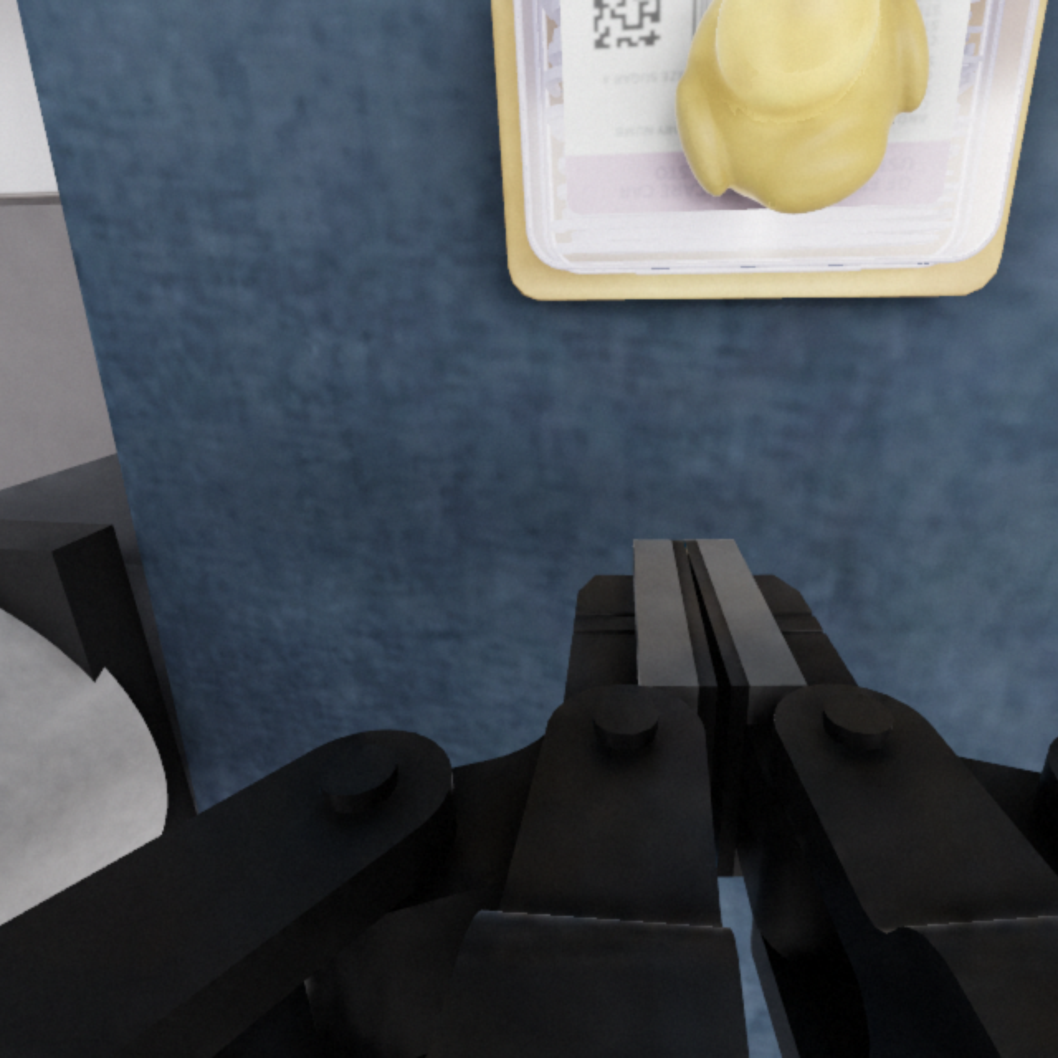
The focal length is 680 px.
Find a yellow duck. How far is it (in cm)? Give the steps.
Position in the image: (781, 106)
Endpoints: (674, 107), (918, 107)
Span in pixels = 918 - 674 = 244 px
Physical span ~ 3.8 cm
Depth = focal length * physical span / span in pixels = 680 * 3.8 / 244 = 10.6 cm
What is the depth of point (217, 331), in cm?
20.5
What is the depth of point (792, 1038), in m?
0.05
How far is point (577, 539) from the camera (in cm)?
21.4
